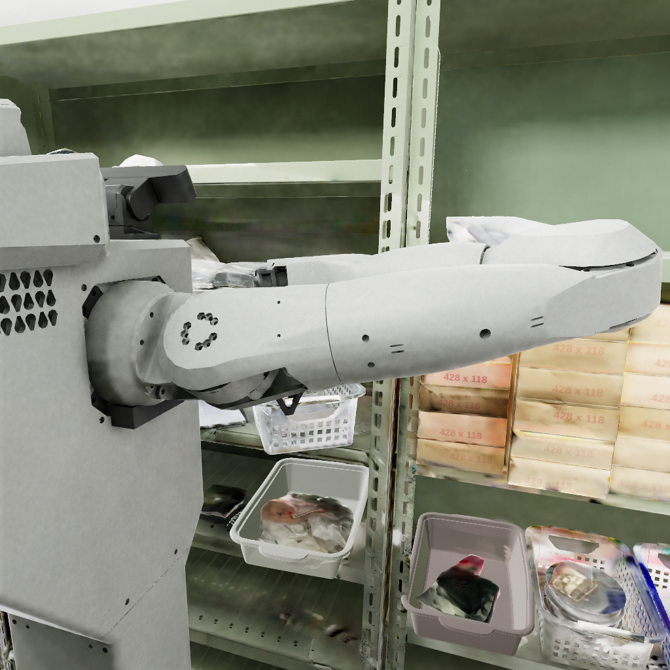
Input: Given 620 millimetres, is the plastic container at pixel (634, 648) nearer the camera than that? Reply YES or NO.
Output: NO.
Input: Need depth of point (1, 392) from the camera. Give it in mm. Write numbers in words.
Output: Four hundred thirty-seven millimetres.
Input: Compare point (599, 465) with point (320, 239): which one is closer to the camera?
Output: Point (599, 465).
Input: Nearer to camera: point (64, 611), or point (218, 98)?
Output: Point (64, 611).
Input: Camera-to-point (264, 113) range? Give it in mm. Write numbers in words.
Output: One thousand one hundred sixty-nine millimetres.
